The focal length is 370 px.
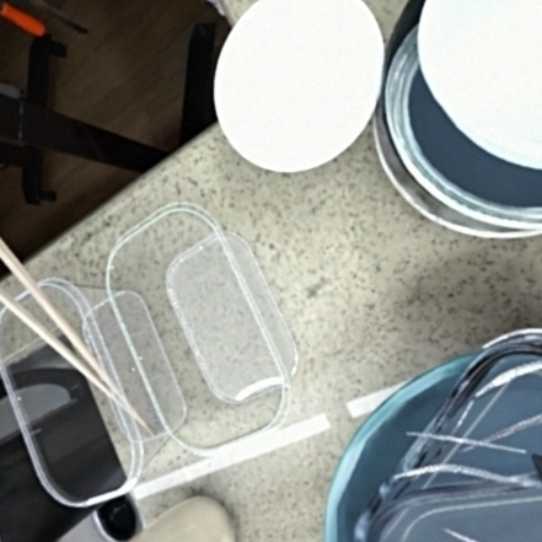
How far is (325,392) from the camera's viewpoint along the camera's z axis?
0.32 meters

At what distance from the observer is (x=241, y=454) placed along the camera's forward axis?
0.37m

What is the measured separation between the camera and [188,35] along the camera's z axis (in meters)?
1.40

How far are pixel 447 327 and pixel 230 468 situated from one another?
254mm

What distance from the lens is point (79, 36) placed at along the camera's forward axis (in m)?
1.64

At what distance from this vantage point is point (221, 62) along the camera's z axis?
0.28 metres

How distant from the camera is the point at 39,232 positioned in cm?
181.7

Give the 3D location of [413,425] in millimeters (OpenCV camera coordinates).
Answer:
(112, 114, 254)

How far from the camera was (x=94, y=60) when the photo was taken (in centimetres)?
161.6

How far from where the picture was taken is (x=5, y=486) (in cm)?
44.7

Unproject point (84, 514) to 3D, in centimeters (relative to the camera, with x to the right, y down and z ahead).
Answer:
(-21.9, 31.1, 50.8)

